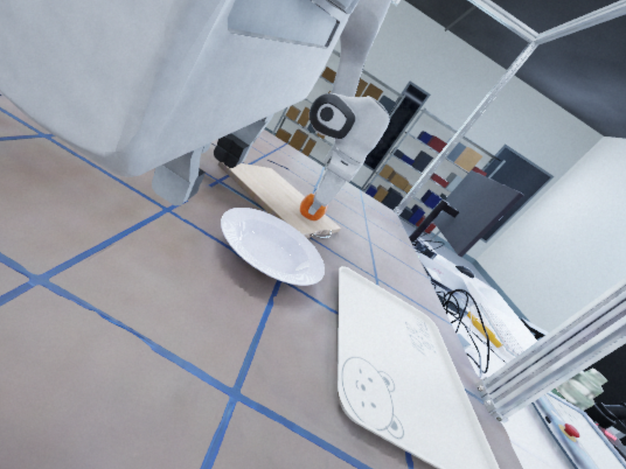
camera distance pixel column 299, row 176 minus the white tray at column 395, row 399: 746 mm
est. distance the white round plate at column 262, row 243 to pixel column 257, row 155: 617 mm
depth to pixel column 332, row 263: 721 mm
pixel column 157, row 368 vs the white round plate at column 262, row 243 farther: The white round plate at column 262, row 243
camera-to-pixel column 257, row 155 distance: 1114 mm
pixel column 607, row 336 depth (from camera): 495 mm
nearest pick (pixel column 593, row 414, pixel column 148, row 153): Pixel column 148, row 153
